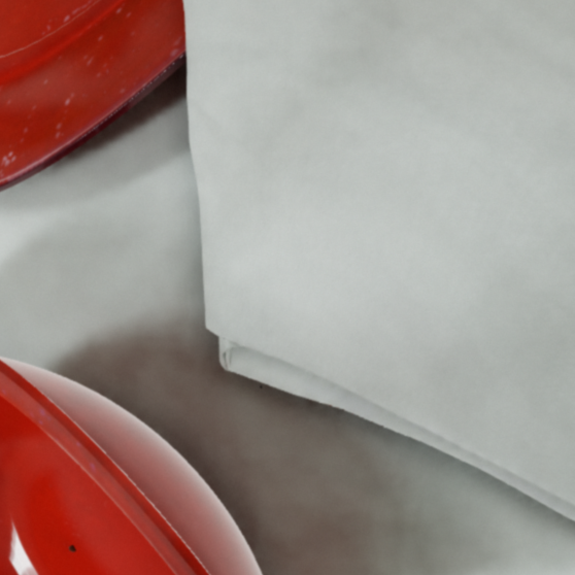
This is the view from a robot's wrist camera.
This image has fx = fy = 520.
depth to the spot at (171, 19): 4.1 inches
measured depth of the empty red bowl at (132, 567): 5.4 inches
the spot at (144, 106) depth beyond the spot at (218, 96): 1.2 inches
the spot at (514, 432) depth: 3.6 inches
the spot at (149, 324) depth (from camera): 5.2 inches
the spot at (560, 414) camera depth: 3.5 inches
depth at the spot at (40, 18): 5.3 inches
